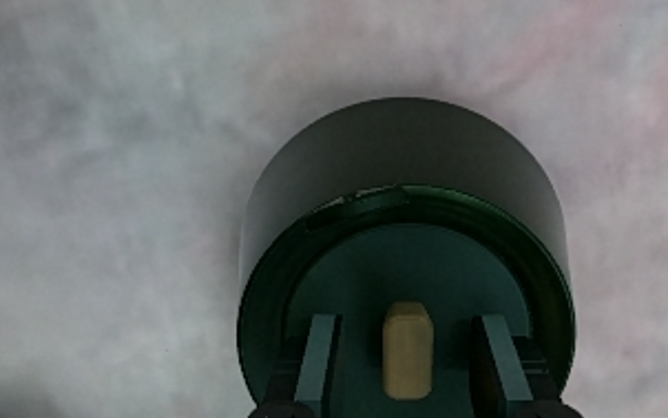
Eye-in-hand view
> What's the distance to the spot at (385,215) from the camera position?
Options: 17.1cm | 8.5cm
17.1cm
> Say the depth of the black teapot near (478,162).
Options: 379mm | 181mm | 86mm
181mm
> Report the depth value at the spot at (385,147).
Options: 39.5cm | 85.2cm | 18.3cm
18.3cm
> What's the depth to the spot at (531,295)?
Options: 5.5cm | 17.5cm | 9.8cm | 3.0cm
17.5cm
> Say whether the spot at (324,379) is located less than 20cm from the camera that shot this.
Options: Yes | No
Yes
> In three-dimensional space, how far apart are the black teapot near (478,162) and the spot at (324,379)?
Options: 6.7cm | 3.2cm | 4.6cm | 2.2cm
6.7cm
